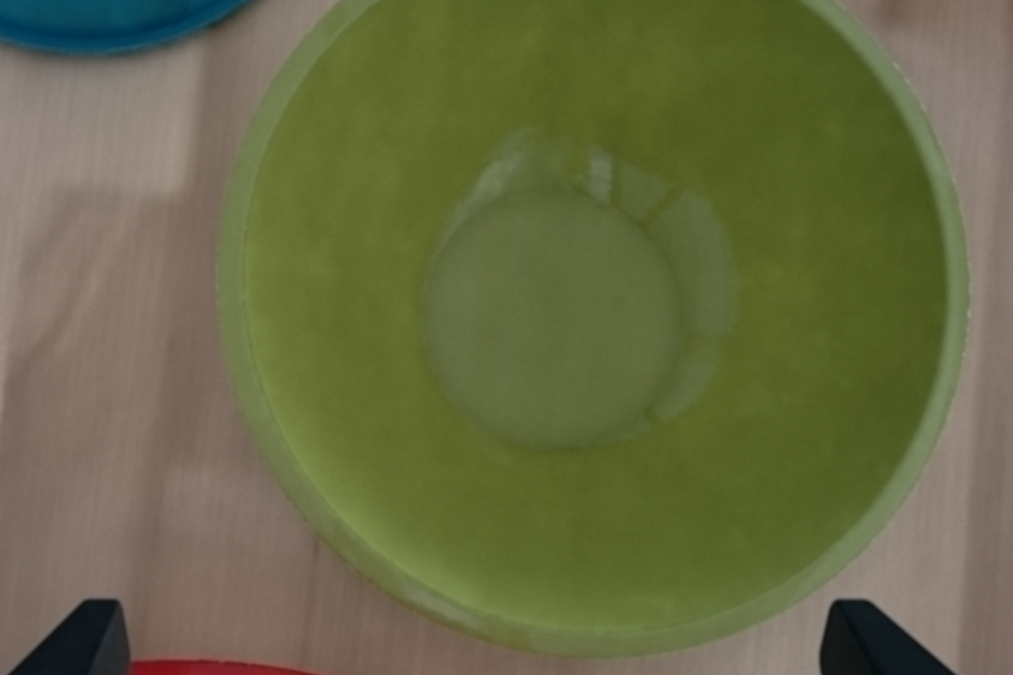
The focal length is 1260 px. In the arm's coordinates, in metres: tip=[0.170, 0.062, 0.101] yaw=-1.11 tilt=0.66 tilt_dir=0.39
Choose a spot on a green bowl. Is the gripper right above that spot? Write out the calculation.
Green bowl: pixel (549, 395)
Going straight down, the gripper lands at: (411, 560)
Error right in the picture ≈ 0.045 m
Error up in the picture ≈ 0.046 m
Picture right, in the arm's axes = (cos(yaw), sin(yaw)) = (cos(-1.11), sin(-1.11)) = (0.445, -0.896)
Picture up, in the arm's axes = (-sin(yaw), cos(yaw)) = (0.896, 0.445)
Move = error right × picture right + error up × picture up = 0.045 × (0.445, -0.896) + 0.046 × (0.896, 0.445) = (0.061, -0.020) m
Goal = tip + move = (0.170, 0.062) + (0.061, -0.020) = (0.231, 0.042) m
Length of the move = √(0.061² + (-0.020)²) = 0.064 m
Lined up (within 0.02 m)? 0.064 ≥ 0.02, so no
